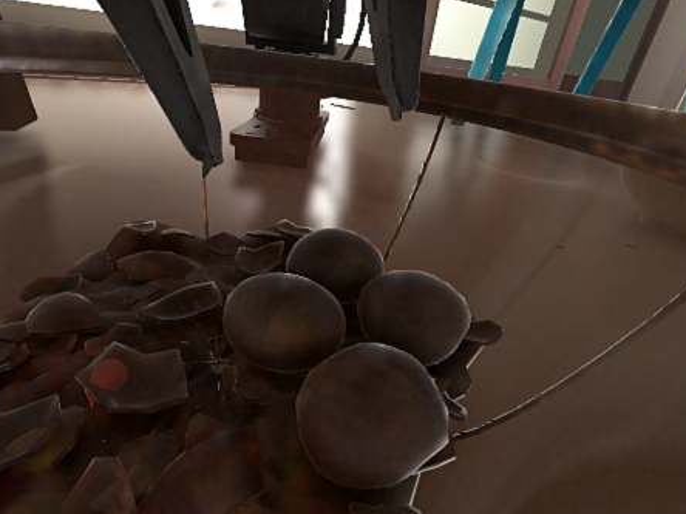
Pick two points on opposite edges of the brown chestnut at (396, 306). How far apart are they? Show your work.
True span ≈ 2.7 cm
Opposite edges: (361, 290), (463, 336)
Apparent span = √((463 − 361)² + (336 − 290)²) = 112 px
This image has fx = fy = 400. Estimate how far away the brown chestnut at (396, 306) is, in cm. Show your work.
Depth = focal length × true span / apparent span = 400 × 2.7 / 112 = 9.6 cm
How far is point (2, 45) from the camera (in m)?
0.110
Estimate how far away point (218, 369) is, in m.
0.090
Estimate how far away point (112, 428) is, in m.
0.074
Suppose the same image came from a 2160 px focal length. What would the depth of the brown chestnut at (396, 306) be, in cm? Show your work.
Depth = focal length × true span / apparent span = 2160 × 2.7 / 112 = 52.1 cm
